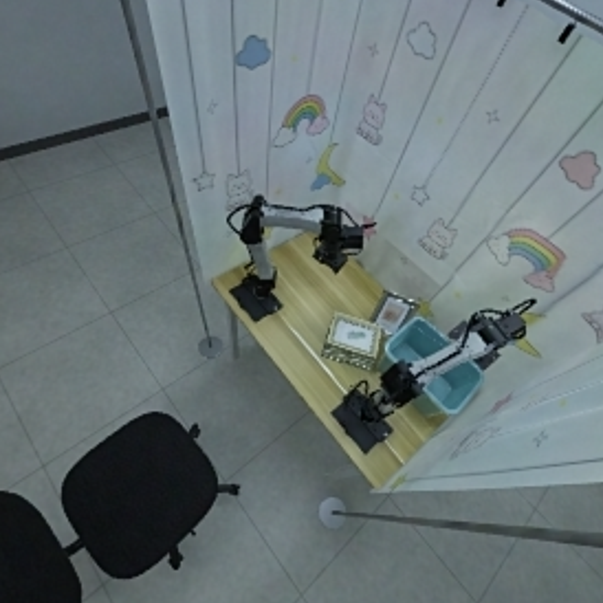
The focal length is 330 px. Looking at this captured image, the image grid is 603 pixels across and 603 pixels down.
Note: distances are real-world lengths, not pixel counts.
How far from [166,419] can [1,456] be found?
37.58 inches

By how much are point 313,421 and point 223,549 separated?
28.45 inches

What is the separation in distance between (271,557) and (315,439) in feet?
1.869

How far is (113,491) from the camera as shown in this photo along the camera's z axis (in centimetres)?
116.5

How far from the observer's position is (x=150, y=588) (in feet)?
4.578

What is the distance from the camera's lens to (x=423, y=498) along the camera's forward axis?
5.576 ft

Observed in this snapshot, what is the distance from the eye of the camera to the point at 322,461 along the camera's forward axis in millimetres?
1740

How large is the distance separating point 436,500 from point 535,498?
59.8 centimetres

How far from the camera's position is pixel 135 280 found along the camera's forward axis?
2.181 metres

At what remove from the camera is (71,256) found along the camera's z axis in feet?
7.270

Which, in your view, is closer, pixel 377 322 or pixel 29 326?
pixel 377 322

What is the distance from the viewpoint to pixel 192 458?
124.5 centimetres

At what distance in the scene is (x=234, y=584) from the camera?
4.696 feet

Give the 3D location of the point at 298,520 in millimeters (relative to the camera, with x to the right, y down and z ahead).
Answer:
(-1, 1072, 1585)

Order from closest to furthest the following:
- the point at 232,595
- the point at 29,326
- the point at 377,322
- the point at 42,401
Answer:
the point at 377,322
the point at 232,595
the point at 42,401
the point at 29,326

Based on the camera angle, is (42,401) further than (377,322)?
Yes

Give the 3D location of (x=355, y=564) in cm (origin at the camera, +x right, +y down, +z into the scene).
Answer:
(27.1, 124.9, 151.6)

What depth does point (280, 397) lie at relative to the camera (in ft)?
6.218

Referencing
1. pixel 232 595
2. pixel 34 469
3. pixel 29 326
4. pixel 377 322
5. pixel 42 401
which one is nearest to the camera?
pixel 377 322

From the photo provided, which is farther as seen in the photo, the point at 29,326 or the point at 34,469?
the point at 29,326

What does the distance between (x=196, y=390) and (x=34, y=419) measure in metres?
0.776

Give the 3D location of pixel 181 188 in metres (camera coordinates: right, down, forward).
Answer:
(-0.904, -0.880, 2.665)

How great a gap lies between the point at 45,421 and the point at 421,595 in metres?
2.013
